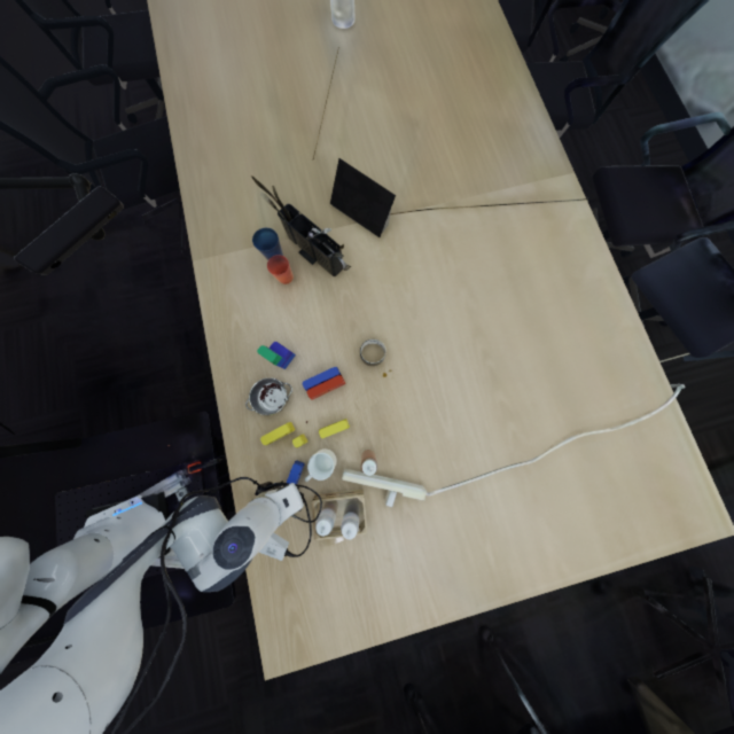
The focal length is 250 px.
**Which sits further from the lens, the surface at (234, 377) or the surface at (367, 124)? Reply in plain English.**
The more distant is the surface at (367, 124).

**Which is closest to the camera between the surface at (279, 14) and the black cutlery holder at pixel (304, 229)? Reply in plain English.**
The closer one is the black cutlery holder at pixel (304, 229).

**More than 400 mm between the camera and the black rectangular panel at pixel (349, 189)?**
yep

**I want the one farther from the camera, the chair at pixel (622, 211) or the orange cup at pixel (283, 268). Reply in plain English.**
The chair sits farther back.

**The surface at (677, 517) — depth in mm? Reply in plain English.**
It's 822 mm away.

**Camera-to-surface at (622, 455) range in mm? Reply in plain English.**
852 mm or so.

**what is distance between the black cutlery holder at pixel (304, 229) and the black rectangular panel at pixel (349, 189)
(Unit: mm) Reply in plain English.**
Around 214 mm.

